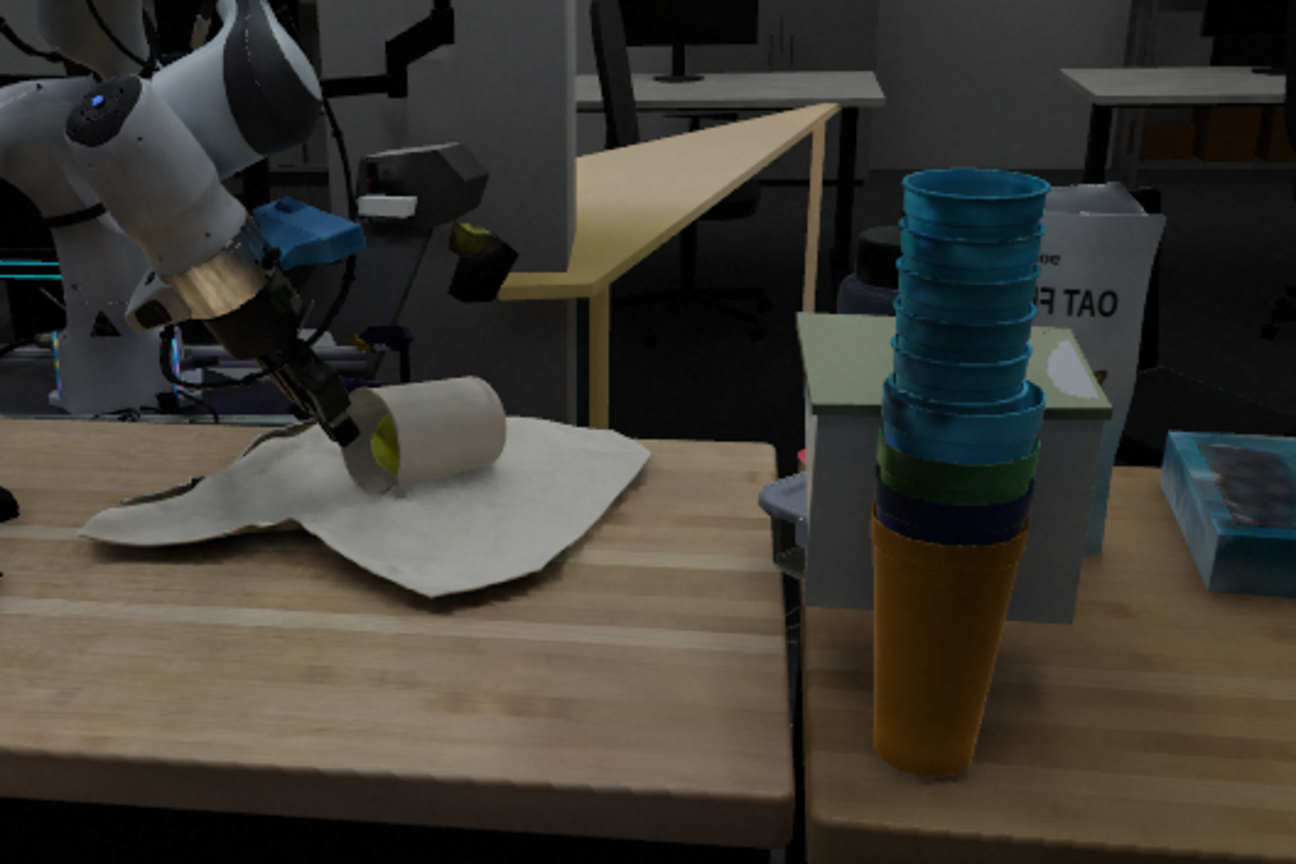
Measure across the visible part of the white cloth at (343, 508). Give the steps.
Real span ≈ 40.9 cm
Edges: (115, 508), (608, 508)
Apparent span = 608 - 115 = 493 px
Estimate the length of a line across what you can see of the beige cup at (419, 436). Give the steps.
Real span ≈ 14.0 cm
Edges: (348, 444), (505, 427)
Apparent span = sqrt((505 - 348)^2 + (444 - 427)^2) = 158 px
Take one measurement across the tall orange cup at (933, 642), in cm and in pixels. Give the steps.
Real span ≈ 7.0 cm
Edges: (874, 637), (998, 649)
Apparent span = sqrt((998 - 874)^2 + (649 - 637)^2) = 125 px
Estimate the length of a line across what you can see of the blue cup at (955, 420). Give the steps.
Real span ≈ 8.4 cm
Edges: (883, 420), (1043, 420)
Apparent span = 1043 - 883 = 160 px
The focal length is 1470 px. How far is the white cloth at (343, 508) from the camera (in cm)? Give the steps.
Distance = focal length * real span / apparent span = 1470 * 40.9 / 493 = 122.0 cm
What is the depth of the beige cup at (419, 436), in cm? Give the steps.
Distance = focal length * real span / apparent span = 1470 * 14.0 / 158 = 130.3 cm
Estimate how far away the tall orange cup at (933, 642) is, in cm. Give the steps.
Distance = focal length * real span / apparent span = 1470 * 7.0 / 125 = 82.3 cm
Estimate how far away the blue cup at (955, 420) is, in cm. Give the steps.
Distance = focal length * real span / apparent span = 1470 * 8.4 / 160 = 77.2 cm
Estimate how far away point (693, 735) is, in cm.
93.2
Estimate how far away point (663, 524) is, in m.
1.236
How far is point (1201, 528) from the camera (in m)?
1.137
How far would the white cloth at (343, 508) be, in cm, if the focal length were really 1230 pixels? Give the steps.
Distance = focal length * real span / apparent span = 1230 * 40.9 / 493 = 102.0 cm
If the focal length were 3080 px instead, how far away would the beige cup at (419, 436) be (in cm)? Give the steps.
Distance = focal length * real span / apparent span = 3080 * 14.0 / 158 = 272.9 cm
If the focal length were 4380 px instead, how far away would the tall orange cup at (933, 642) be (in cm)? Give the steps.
Distance = focal length * real span / apparent span = 4380 * 7.0 / 125 = 245.3 cm
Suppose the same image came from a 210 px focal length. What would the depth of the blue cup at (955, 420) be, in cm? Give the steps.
Distance = focal length * real span / apparent span = 210 * 8.4 / 160 = 11.0 cm
